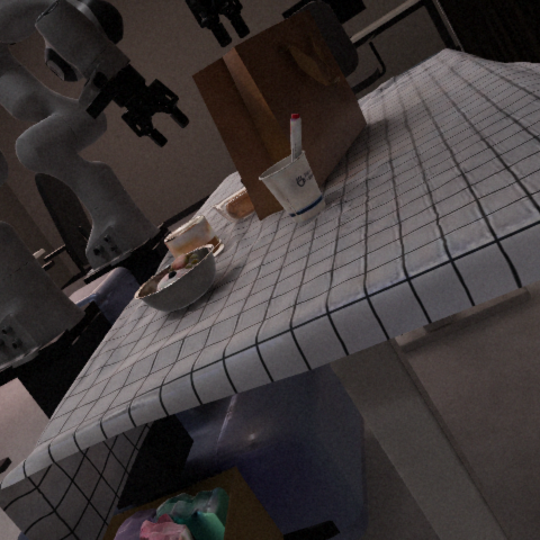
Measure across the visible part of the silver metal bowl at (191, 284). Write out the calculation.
Real size ≈ 11.0 cm
Edge pixels: (148, 305), (214, 261)
Apparent size = √((214 - 148)² + (305 - 261)²) = 79 px
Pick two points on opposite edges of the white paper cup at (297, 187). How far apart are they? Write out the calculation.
Real size ≈ 6.0 cm
Edge pixels: (276, 198), (314, 179)
Apparent size = √((314 - 276)² + (198 - 179)²) = 42 px
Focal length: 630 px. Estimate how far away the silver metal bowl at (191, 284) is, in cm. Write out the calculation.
Distance = focal length × real size / apparent size = 630 × 11.0 / 79 = 87.7 cm
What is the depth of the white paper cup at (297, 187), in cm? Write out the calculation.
Distance = focal length × real size / apparent size = 630 × 6.0 / 42 = 90.0 cm
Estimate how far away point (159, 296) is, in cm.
83.7
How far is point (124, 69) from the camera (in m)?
1.20
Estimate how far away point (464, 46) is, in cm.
203.1
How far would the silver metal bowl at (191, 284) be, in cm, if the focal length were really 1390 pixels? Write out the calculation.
Distance = focal length × real size / apparent size = 1390 × 11.0 / 79 = 193.5 cm
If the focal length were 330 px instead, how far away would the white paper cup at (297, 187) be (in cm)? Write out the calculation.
Distance = focal length × real size / apparent size = 330 × 6.0 / 42 = 47.1 cm
